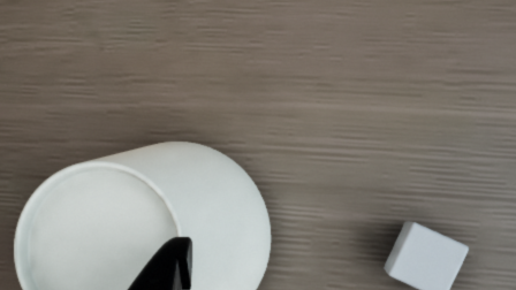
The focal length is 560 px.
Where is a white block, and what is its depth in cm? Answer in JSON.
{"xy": [412, 253], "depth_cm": 18.2}
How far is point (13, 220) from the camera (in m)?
0.225
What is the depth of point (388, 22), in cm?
20.4
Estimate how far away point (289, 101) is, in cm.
20.9
